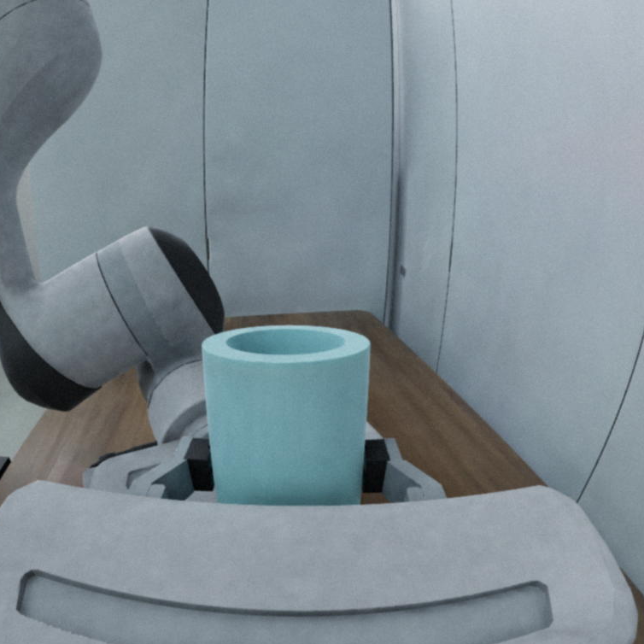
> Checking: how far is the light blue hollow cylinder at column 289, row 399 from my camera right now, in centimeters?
11.4 cm.
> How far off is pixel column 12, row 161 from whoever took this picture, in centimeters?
20.4 cm.
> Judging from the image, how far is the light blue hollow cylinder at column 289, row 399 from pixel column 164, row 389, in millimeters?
176 mm.
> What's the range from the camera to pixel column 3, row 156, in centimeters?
19.1 cm.
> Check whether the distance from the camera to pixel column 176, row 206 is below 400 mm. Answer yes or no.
No.
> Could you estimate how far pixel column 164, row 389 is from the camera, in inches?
10.0 in.
